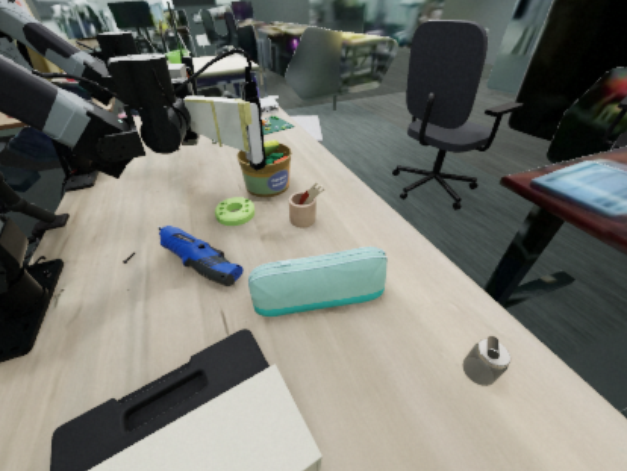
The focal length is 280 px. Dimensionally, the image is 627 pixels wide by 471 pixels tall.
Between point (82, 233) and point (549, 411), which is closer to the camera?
point (549, 411)

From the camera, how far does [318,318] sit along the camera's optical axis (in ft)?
1.464

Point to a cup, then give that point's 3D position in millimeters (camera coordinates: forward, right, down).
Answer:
(305,217), at (588, -26, -43)

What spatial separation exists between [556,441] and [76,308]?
2.222ft

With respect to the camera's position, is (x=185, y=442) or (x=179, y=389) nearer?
(x=185, y=442)

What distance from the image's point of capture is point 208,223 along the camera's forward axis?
2.019 feet

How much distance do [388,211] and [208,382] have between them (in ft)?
1.636

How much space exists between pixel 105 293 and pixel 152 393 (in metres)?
0.252

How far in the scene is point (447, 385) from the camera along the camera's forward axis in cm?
38.3

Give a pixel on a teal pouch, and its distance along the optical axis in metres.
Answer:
(280, 277), 0.411 metres

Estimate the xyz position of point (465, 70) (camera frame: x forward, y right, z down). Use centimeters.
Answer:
(154.0, 78.9, -89.4)

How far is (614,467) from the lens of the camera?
13.07 inches

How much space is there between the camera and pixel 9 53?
21.92 inches

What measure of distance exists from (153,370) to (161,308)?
0.103 metres

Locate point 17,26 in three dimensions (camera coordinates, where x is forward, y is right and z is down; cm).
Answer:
(51.9, -63.0, -44.4)

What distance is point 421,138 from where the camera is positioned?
189.9 centimetres

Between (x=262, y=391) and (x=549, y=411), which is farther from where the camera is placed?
(x=549, y=411)

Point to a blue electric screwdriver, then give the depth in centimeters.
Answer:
[188, 253], 49.2 centimeters

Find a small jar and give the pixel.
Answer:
(477, 365)

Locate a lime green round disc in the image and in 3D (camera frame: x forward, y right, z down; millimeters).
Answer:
(224, 209), at (622, -210, -63)

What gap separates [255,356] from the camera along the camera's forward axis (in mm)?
349

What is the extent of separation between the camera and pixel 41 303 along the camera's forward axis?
1.418ft
